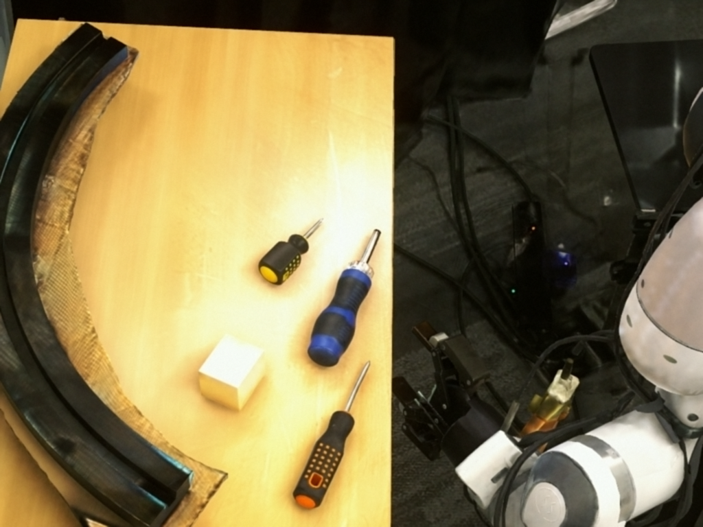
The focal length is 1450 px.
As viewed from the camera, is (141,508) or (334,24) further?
(334,24)

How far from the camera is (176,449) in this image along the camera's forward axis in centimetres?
132.5

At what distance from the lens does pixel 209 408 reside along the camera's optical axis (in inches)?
56.02

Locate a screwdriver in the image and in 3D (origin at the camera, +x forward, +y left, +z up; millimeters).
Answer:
(275, 259), at (1504, 79, 4)

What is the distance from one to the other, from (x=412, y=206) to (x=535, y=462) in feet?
4.502

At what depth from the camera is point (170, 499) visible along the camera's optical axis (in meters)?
1.280

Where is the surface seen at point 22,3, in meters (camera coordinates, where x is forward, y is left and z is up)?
(2.173, 0.493, 0.389)

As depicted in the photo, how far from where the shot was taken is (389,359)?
4.821ft

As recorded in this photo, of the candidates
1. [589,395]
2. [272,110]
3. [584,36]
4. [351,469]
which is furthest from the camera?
[584,36]

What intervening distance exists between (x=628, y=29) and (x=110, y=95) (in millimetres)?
1746

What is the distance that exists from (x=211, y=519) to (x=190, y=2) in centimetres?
122.0

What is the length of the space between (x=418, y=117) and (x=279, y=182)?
126.8cm

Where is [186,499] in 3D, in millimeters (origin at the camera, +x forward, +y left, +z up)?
(1295, 147, -211)

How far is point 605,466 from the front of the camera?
4.541ft

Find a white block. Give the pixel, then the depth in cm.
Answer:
(223, 379), 139.1 cm

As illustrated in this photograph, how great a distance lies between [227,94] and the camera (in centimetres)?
169.1

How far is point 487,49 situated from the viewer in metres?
2.898

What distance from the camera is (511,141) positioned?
9.443 ft

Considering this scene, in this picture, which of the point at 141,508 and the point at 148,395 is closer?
the point at 141,508
